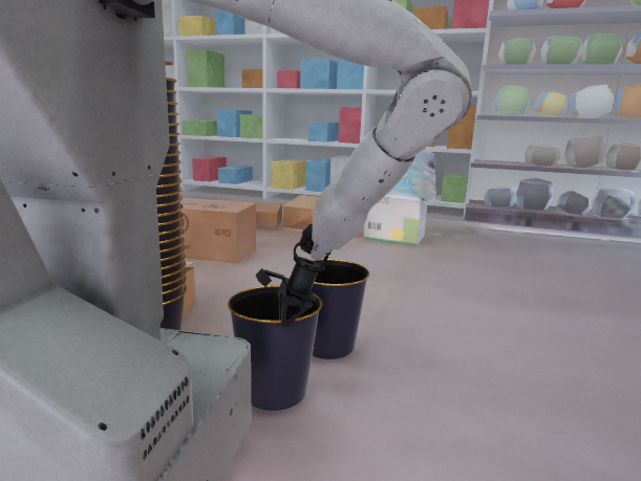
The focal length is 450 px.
- Which of the spot at pixel (343,212) or the spot at pixel (142,128) is the shorter distance from the camera?
- The spot at pixel (142,128).
- Along the viewing direction, how far away is the spot at pixel (205,253), in mm?
- ~2346 millimeters.
- Is the spot at pixel (112,354) farther from the camera than the spot at pixel (243,342), or is it the other way around?
- The spot at pixel (243,342).
- Tell me the distance from the viewpoint to the spot at pixel (314,36). Answer in mm.
- ~662 millimeters.
- What's the camera's distance to the spot at pixel (105,67), in mm?
- ~668 millimeters.
- Let me check the distance from the spot at pixel (112,354) to the spot at pixel (142,128). Answer in mm.
- ~384 millimeters.
- Calculate the distance from the spot at pixel (243,342) to the spot at pixel (343,212). Answer in mm.
- ~369 millimeters.
